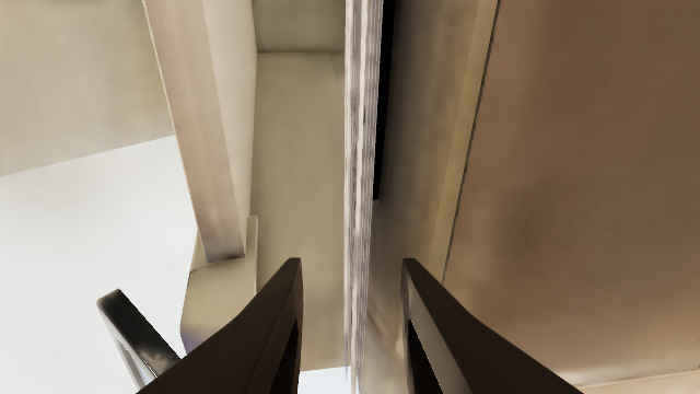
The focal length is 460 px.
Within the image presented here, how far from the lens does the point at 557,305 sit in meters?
0.165

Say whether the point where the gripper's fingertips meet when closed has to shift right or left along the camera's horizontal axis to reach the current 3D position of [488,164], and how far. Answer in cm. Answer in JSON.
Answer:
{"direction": "right", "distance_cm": 3.6}

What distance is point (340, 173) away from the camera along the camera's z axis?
278 millimetres

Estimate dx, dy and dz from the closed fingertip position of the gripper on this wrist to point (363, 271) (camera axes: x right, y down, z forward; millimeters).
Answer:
(4, 2, 20)

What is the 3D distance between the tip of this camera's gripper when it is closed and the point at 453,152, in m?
0.041

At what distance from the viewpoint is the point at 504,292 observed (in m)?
0.156

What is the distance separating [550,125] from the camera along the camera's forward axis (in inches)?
4.60

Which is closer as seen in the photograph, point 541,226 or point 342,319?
point 541,226

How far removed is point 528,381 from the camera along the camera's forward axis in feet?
0.198

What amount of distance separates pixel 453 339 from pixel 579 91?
0.074 m

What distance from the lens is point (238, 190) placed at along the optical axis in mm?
205

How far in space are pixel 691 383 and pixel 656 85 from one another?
0.563ft

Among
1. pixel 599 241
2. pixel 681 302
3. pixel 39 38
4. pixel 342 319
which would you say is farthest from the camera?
pixel 39 38

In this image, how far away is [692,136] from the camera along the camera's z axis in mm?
126

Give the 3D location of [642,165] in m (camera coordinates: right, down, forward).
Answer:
(0.082, -0.009, 0.130)

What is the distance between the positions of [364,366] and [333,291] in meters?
0.037

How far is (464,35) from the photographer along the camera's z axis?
4.00 inches

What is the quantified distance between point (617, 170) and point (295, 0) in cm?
34.9

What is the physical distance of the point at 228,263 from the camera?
208mm

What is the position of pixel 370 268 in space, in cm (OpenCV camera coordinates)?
(0.8, 2.7, 17.3)

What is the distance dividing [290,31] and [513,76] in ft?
1.162

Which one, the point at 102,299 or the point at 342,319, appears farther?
the point at 342,319

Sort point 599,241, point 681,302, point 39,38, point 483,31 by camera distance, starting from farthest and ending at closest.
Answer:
point 39,38 > point 681,302 > point 599,241 > point 483,31

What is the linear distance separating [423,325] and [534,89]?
0.063 metres

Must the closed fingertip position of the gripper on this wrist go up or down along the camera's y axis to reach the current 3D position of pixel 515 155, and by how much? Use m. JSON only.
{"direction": "up", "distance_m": 0.031}

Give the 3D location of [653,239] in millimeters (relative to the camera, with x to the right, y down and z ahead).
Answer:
(98, 14, 150)

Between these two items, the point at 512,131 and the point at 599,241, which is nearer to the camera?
the point at 512,131
